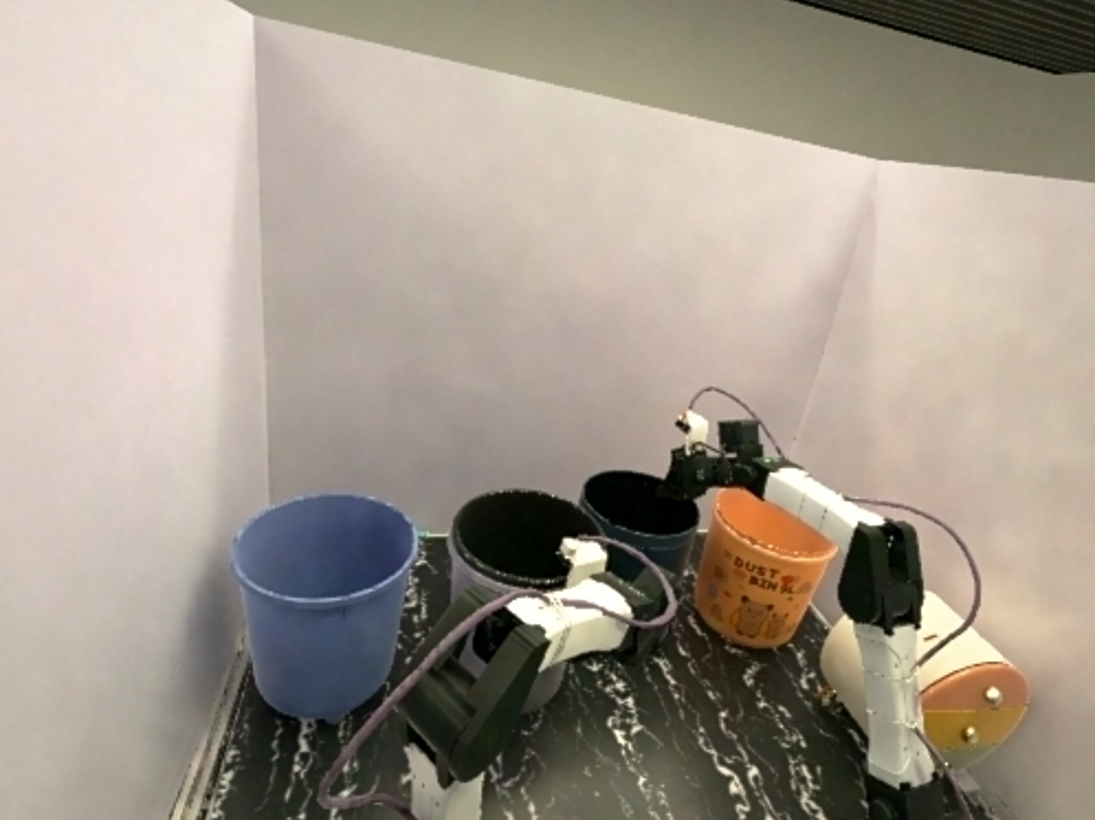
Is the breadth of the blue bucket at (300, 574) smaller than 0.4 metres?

Yes.

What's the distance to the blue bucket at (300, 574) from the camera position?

Around 0.989 metres.

